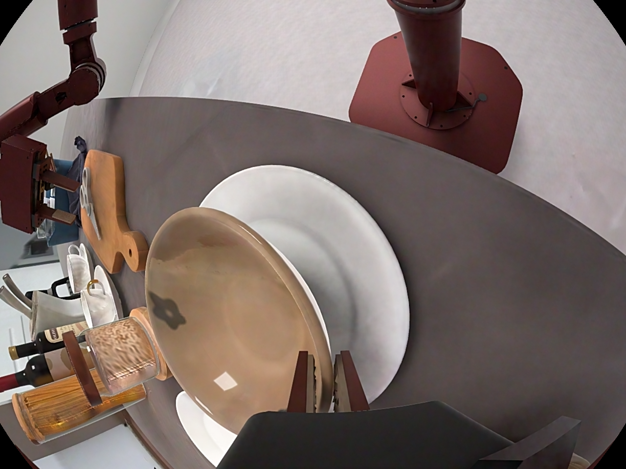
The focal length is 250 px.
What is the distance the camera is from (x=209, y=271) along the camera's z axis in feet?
0.49

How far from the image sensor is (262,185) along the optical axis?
0.15 m

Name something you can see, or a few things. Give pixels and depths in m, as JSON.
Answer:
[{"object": "kitchen shears", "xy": [88, 202], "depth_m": 0.328}]

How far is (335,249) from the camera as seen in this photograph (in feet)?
0.46

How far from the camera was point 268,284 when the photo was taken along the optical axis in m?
0.14

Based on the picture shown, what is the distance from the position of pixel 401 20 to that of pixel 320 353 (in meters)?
0.52

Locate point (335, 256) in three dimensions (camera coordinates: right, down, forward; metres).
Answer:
(0.013, 0.012, 0.141)

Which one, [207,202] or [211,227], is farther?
[207,202]

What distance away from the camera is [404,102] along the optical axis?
0.71m

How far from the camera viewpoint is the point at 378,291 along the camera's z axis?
0.403ft

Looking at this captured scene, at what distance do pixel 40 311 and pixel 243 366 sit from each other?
616mm

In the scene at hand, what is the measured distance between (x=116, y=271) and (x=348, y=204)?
14.89 inches

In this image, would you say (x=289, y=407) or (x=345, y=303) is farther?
(x=345, y=303)

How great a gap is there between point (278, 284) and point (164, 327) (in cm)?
9.0

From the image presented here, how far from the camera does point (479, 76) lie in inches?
22.93

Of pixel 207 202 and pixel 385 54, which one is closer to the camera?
pixel 207 202

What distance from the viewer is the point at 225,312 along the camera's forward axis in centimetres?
15.6

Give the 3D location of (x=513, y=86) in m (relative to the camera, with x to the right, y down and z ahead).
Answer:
(0.651, -0.480, 0.531)
